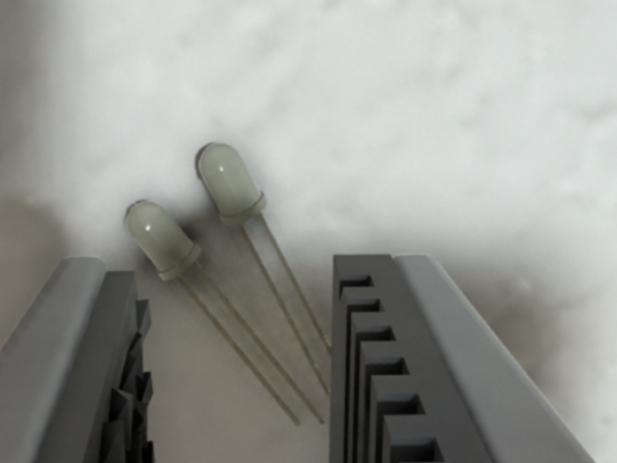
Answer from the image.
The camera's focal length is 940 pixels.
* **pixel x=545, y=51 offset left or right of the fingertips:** right: 0.034 metres
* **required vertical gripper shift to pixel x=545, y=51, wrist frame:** up: 0.021 metres
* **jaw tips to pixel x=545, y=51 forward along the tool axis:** 0.042 metres
